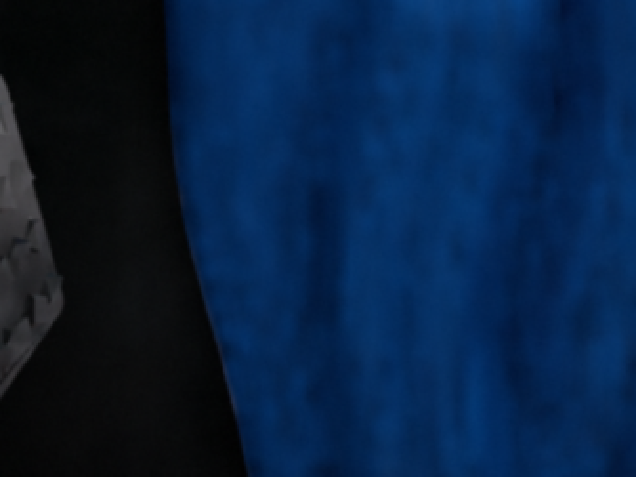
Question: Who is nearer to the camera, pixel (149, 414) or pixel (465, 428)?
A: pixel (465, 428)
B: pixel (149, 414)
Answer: A

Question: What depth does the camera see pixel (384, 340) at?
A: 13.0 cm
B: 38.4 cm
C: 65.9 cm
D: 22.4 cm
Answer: D

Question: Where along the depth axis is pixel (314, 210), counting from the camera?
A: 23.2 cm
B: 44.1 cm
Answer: A

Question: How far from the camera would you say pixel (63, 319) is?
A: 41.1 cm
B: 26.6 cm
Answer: B

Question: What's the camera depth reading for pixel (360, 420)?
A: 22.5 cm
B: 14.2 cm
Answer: A

